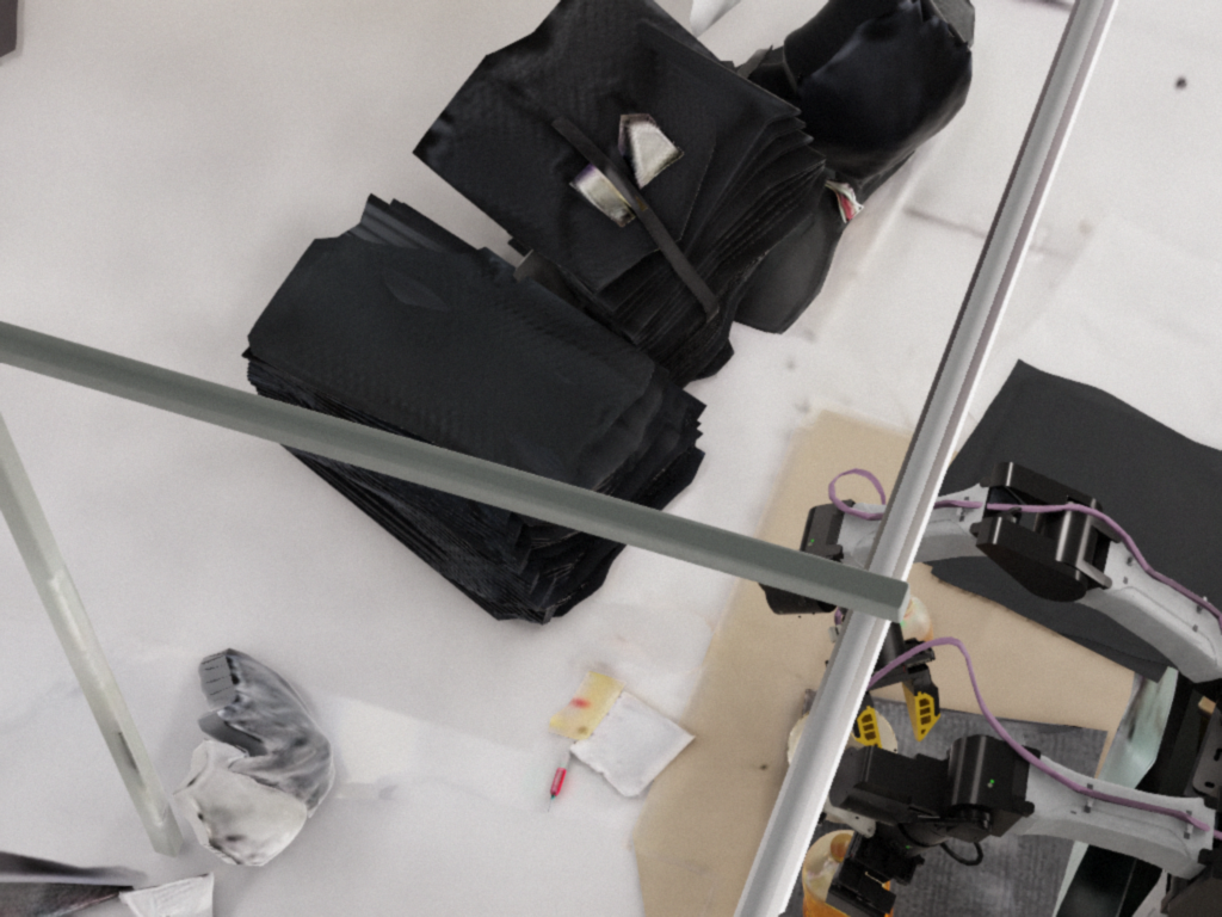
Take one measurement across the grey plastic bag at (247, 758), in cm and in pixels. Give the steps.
True size: about 15.1 cm
Endpoints: (195, 748), (333, 776)
Apparent size = sqrt((333 - 195)^2 + (776 - 748)^2) = 141 px
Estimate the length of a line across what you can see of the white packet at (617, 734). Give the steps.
True size: about 9.1 cm
Endpoints: (591, 767), (643, 703)
Apparent size = sqrt((643 - 591)^2 + (767 - 703)^2) = 82 px
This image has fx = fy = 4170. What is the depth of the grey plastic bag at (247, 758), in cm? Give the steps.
Distance = focal length * true size / apparent size = 4170 * 15.1 / 141 = 446.6 cm
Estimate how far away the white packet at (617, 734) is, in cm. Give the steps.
Distance = focal length * true size / apparent size = 4170 * 9.1 / 82 = 462.8 cm
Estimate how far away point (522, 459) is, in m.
4.376
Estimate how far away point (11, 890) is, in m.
4.362
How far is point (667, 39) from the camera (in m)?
4.554
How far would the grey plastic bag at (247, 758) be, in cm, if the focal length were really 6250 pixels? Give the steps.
Distance = focal length * true size / apparent size = 6250 * 15.1 / 141 = 669.3 cm
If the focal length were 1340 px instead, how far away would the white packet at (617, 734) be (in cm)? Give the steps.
Distance = focal length * true size / apparent size = 1340 * 9.1 / 82 = 148.7 cm
